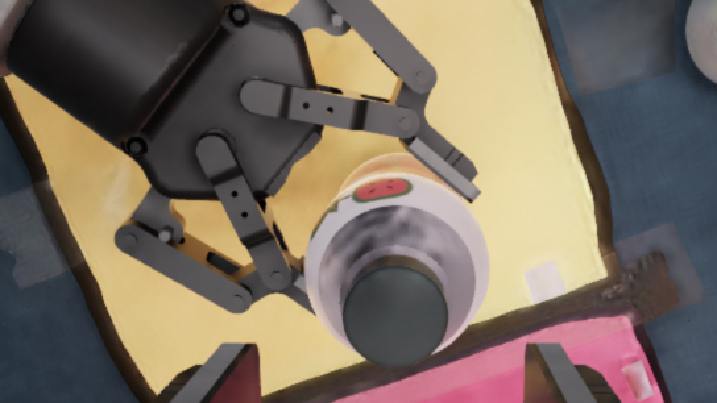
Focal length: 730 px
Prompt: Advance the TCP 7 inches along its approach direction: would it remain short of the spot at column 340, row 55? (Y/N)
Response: Y

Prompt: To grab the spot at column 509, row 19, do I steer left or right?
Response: right

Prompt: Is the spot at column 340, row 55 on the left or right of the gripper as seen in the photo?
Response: left

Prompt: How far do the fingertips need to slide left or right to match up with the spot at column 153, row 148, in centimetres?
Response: 9.5 centimetres to the left

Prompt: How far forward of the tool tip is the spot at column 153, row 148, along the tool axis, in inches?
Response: 5.2 inches

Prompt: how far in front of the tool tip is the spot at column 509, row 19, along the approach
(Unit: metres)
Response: 0.256 metres

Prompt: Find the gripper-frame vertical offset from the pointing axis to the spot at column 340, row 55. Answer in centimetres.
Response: 8.6 centimetres up

